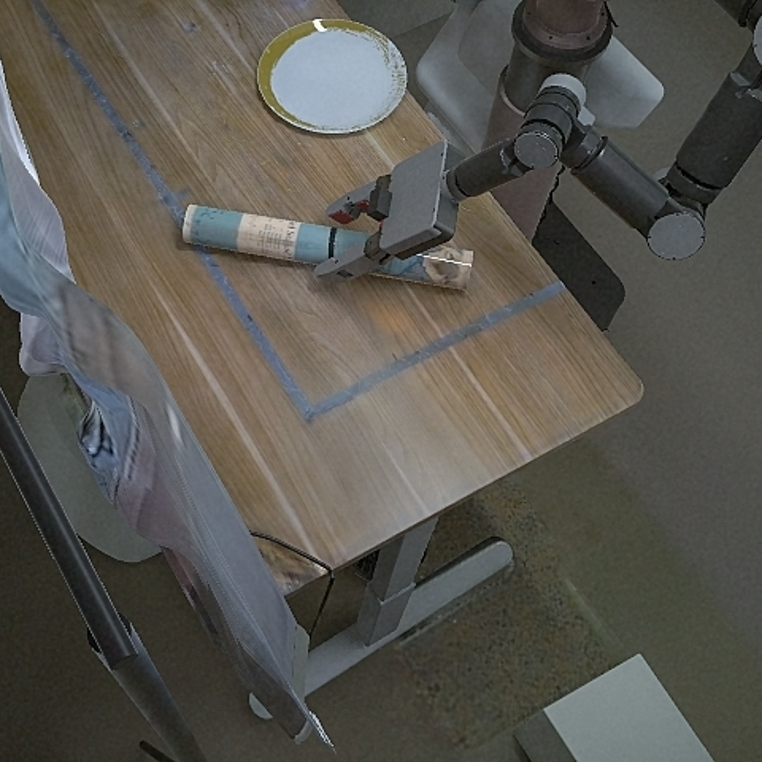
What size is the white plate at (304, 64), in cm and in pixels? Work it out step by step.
Real size: about 26.0 cm
Opposite edges: (257, 76), (406, 76)
Apparent size = 406 - 257 = 149 px
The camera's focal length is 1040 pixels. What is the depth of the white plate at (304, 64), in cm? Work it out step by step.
Depth = focal length * real size / apparent size = 1040 * 26.0 / 149 = 181.5 cm
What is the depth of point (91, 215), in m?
1.701
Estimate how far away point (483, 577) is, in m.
2.288
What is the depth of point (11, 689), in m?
2.209
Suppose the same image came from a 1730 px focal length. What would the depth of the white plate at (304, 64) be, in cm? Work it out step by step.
Depth = focal length * real size / apparent size = 1730 * 26.0 / 149 = 301.9 cm
